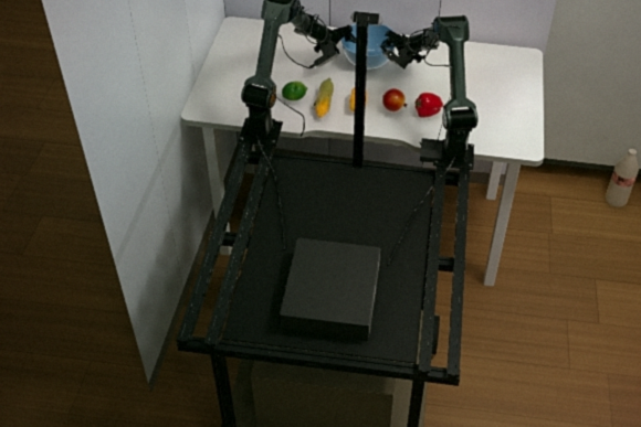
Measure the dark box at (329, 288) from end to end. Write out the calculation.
Real size ~ 22.9 cm
Opposite edges: (287, 283), (374, 294)
Size in pixels = sqrt((374 - 287)**2 + (294 - 283)**2) = 88 px
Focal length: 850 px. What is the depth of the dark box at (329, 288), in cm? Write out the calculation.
Depth = focal length * real size / size in pixels = 850 * 22.9 / 88 = 221.2 cm
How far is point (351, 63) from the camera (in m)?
3.048
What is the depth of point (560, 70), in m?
3.270
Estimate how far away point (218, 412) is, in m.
2.883
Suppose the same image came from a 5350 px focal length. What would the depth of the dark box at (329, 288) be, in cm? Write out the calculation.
Depth = focal length * real size / size in pixels = 5350 * 22.9 / 88 = 1392.2 cm
